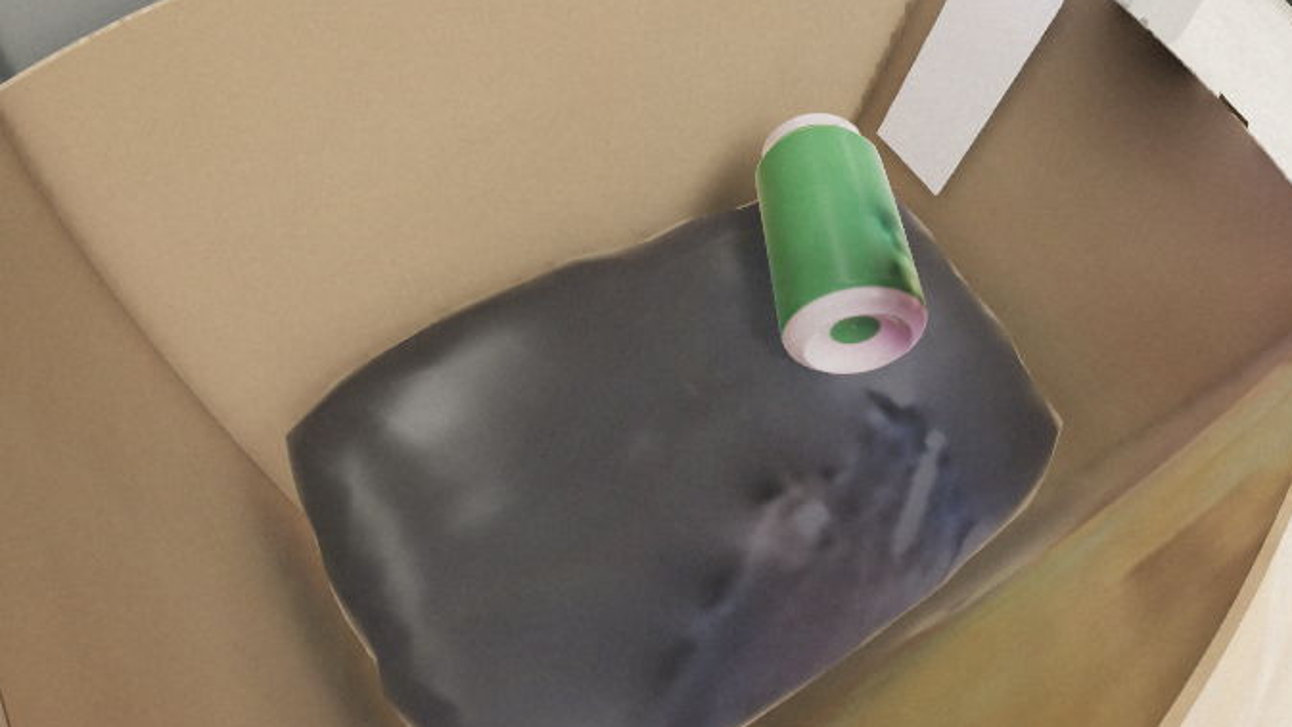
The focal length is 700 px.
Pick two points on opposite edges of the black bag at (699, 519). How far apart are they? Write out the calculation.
Physical size ≈ 21.7 cm
Edge pixels: (547, 270), (802, 688)
Apparent size = sqrt((802 - 547)^2 + (688 - 270)^2) = 490 px
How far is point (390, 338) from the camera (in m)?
0.334
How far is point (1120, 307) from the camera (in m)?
0.319
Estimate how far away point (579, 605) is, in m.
0.257
